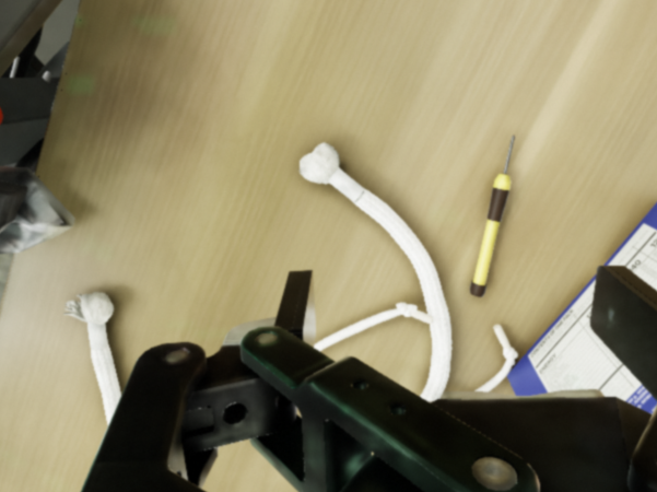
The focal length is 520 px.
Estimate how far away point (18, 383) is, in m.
0.383
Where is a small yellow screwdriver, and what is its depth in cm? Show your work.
Pixel: (500, 180)
Opposite edges: (476, 296), (513, 135)
Apparent span = √((513 − 476)² + (296 − 135)²) = 165 px
Physical span ≈ 10.7 cm
Distance from the camera = focal length × physical span ÷ apparent span = 520 × 10.7 ÷ 165 = 33.7 cm
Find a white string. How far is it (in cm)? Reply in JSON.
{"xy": [418, 315], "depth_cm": 35.0}
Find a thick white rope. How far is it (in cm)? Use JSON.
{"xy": [328, 163], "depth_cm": 31.6}
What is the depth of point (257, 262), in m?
0.356
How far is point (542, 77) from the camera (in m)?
0.321
